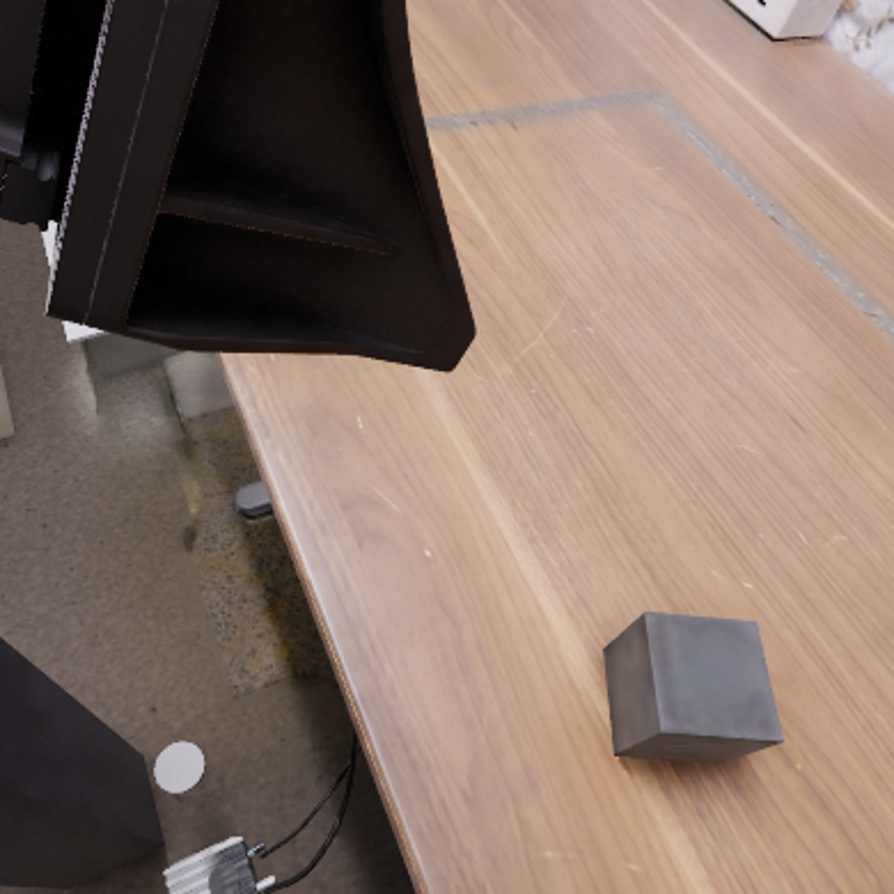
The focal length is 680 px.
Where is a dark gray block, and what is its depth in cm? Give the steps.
Position in the image: (661, 670)
Endpoints: (607, 695), (769, 678)
Size in pixels = sqrt((769 - 607)**2 + (695 - 678)**2) = 163 px
Real size ~ 7.1 cm
Depth = focal length * real size / size in pixels = 680 * 7.1 / 163 = 29.6 cm
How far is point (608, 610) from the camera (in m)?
0.35
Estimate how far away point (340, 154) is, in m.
0.11
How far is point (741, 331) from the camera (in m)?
0.48
